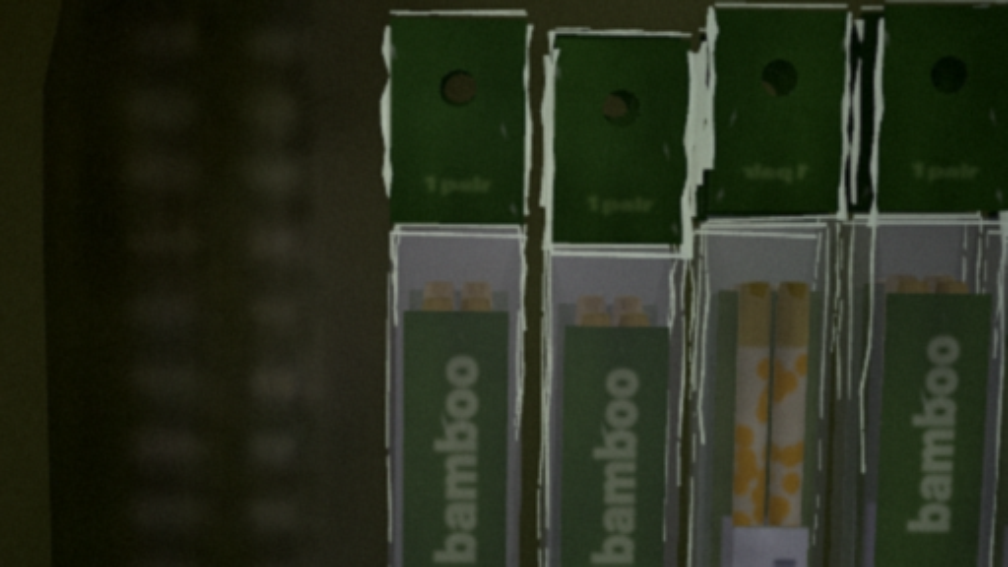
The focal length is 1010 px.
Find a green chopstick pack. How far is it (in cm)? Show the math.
Position in the image: (469, 424)
Edge pixels: (386, 397), (521, 399)
Apparent size = √((521 − 386)² + (399 − 397)²) = 135 px
Physical size ≈ 2.4 cm
Depth = focal length × physical size ÷ apparent size = 1010 × 2.4 ÷ 135 = 18.0 cm
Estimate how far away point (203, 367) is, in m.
0.202
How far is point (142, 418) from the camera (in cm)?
20.3
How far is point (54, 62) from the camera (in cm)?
19.6
